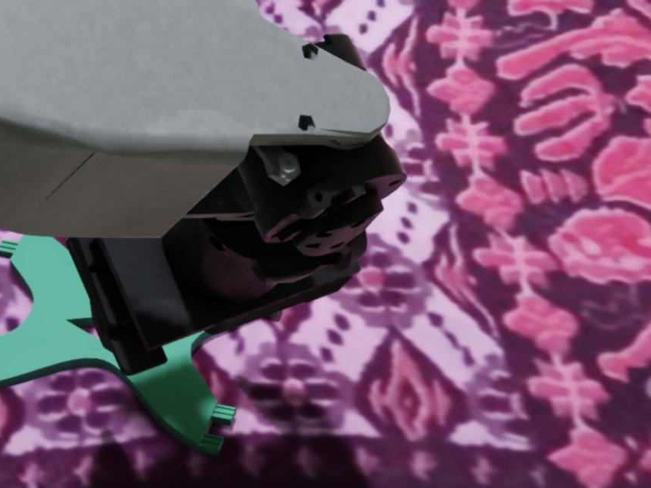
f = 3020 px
### From this vantage point, how far off is the spot at pixel (259, 21)?
[A] 79 cm
[B] 39 cm
[C] 56 cm
[D] 113 cm
[D]

### Checking: how far is the spot at pixel (148, 174) from my camera right now?
[A] 111 cm
[B] 61 cm
[C] 202 cm
[A]

### Tell me the distance from the camera to the spot at pixel (166, 311).
[A] 67 cm
[B] 239 cm
[C] 127 cm
[D] 36 cm
[C]

### Which is closest to the camera between the spot at pixel (358, 168) and the spot at pixel (3, 356)?
[A] the spot at pixel (358, 168)
[B] the spot at pixel (3, 356)
[A]

### Tell me how far into the scene the spot at pixel (211, 326) sits, measured from the camera.
[A] 184 cm
[B] 127 cm
[B]

### In this picture, how far from the camera is the spot at pixel (258, 277)?
[A] 122 cm
[B] 267 cm
[C] 585 cm
[D] 1281 cm
[A]

